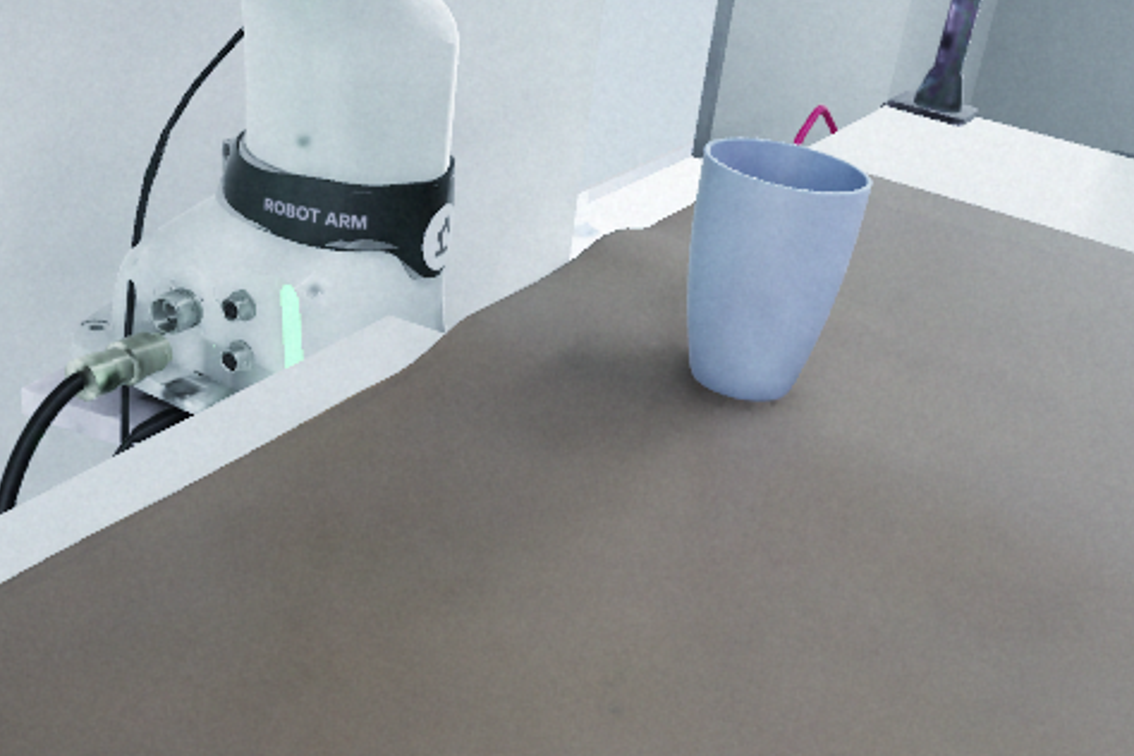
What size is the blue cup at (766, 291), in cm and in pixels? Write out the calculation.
True size: about 12.5 cm
Edges: (748, 399), (791, 143)
Apparent size = sqrt((791 - 748)^2 + (399 - 143)^2) = 260 px
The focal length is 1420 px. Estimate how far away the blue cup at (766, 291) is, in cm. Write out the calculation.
Depth = focal length * true size / apparent size = 1420 * 12.5 / 260 = 68.3 cm
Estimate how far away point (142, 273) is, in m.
0.80
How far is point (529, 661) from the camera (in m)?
0.49
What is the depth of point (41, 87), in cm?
116.9
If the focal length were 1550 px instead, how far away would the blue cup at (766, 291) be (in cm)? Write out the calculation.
Depth = focal length * true size / apparent size = 1550 * 12.5 / 260 = 74.5 cm
